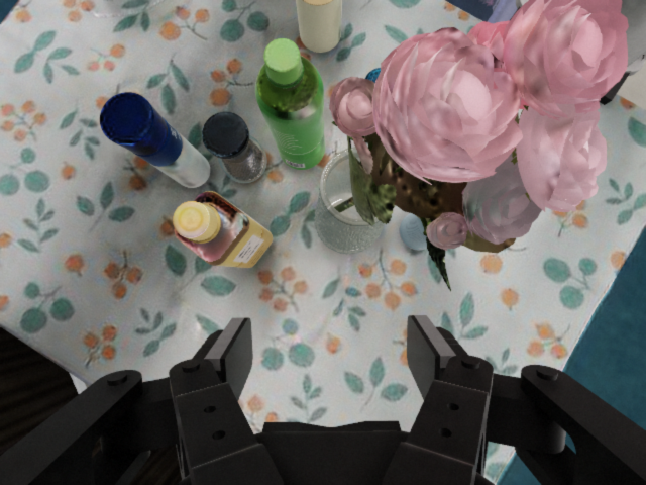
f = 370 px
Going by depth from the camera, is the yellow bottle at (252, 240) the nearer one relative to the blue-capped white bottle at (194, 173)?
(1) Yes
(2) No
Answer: 1
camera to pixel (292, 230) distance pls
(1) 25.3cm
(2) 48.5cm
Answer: 2
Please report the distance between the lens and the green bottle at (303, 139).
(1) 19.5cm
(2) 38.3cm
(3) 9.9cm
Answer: 2
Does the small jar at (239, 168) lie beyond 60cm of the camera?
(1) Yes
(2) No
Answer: 2
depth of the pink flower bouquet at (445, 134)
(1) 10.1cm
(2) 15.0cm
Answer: 2
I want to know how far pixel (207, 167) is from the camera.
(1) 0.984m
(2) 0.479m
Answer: 2
